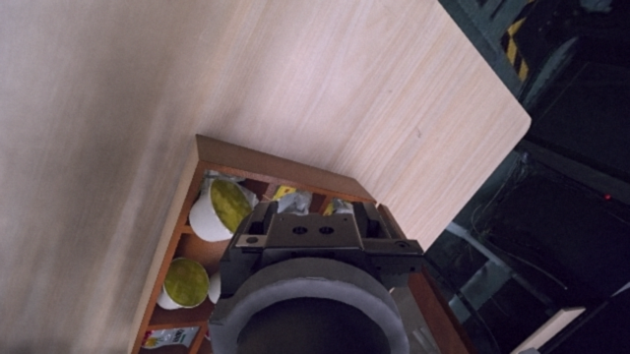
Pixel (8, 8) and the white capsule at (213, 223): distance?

Roughly 172 millimeters.

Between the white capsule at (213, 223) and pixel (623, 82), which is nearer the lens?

The white capsule at (213, 223).

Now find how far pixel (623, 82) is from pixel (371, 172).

Roughly 1552 millimeters.

